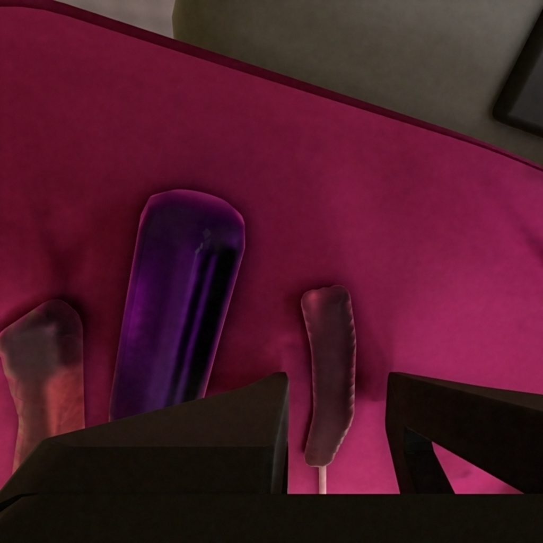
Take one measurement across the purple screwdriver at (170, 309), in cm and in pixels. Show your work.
Real size: about 1.9 cm
Edges: (125, 301), (224, 319)
Apparent size = sqrt((224 - 125)^2 + (319 - 301)^2) = 101 px
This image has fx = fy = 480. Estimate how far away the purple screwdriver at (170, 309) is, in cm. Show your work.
Distance from the camera = focal length * real size / apparent size = 480 * 1.9 / 101 = 9.0 cm
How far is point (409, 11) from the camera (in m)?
0.179
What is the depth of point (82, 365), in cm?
10.8
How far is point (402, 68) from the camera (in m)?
0.188
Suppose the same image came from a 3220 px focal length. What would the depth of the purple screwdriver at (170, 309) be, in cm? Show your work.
Distance from the camera = focal length * real size / apparent size = 3220 * 1.9 / 101 = 60.6 cm
